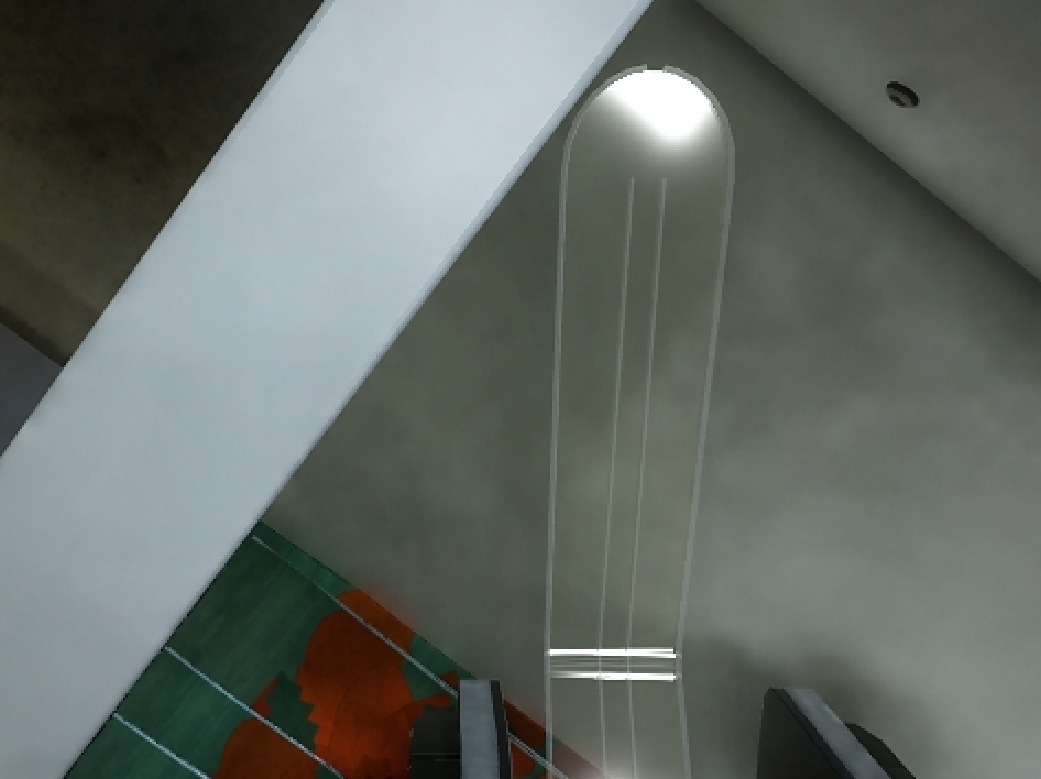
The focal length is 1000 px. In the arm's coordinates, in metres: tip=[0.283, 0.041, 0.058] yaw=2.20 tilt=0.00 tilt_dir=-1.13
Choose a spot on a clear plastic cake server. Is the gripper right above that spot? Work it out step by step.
Clear plastic cake server: pixel (643, 406)
Where the gripper would land: (612, 704)
Error right in the image: about 0.002 m
Error up in the image: about 0.053 m
Image right, in the arm's axes = (cos(yaw), sin(yaw)) = (cos(2.20), sin(2.20)) = (-0.589, 0.808)
Image up, in the arm's axes = (-sin(yaw), cos(yaw)) = (-0.808, -0.589)
Move = error right * image right + error up * image up = 0.002 * (-0.589, 0.808) + 0.053 * (-0.808, -0.589) = (-0.044, -0.030) m
Goal = tip + move = (0.283, 0.041) + (-0.044, -0.030) = (0.239, 0.011) m
Length of the move = sqrt((-0.044)^2 + (-0.030)^2) = 0.053 m
Lined up (within 0.02 m)? 0.053 >= 0.02, so no
